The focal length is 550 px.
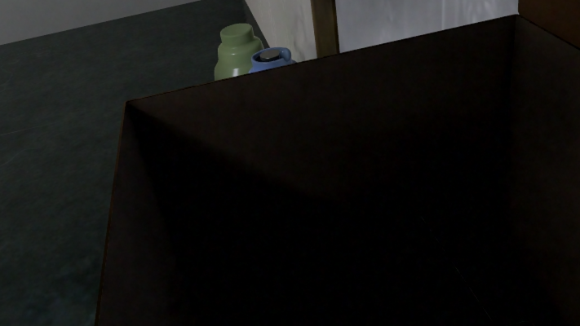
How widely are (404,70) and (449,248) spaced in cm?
16.3

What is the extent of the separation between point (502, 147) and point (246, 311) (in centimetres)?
21.9

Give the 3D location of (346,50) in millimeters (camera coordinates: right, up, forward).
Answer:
(99, 201, 982)

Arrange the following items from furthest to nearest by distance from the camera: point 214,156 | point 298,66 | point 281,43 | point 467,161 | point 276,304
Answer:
point 281,43 > point 276,304 > point 467,161 > point 214,156 > point 298,66

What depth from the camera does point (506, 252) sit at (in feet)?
1.414

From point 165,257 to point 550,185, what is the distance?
0.786 feet

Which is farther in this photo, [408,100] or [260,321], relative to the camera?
[260,321]

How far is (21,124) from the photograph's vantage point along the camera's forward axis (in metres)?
1.817

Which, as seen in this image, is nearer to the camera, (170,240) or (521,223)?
(170,240)

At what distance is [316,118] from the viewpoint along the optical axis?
0.349 meters

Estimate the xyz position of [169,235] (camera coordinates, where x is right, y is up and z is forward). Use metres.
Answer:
(-0.082, -0.049, 0.368)

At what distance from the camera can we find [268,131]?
0.347 m

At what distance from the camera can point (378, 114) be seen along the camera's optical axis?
35.7cm

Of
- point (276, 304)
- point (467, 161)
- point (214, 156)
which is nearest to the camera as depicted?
point (214, 156)

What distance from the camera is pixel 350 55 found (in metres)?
0.330

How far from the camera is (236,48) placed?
3.900 ft

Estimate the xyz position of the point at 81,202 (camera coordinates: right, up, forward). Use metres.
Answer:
(-0.539, -0.102, 1.390)

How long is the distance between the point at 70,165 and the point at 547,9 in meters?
1.467

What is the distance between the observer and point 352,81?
1.116 feet

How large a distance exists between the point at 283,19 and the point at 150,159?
1310mm

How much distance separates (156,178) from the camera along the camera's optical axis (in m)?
0.349

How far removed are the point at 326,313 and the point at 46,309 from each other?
0.976 m

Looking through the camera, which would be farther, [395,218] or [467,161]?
[467,161]
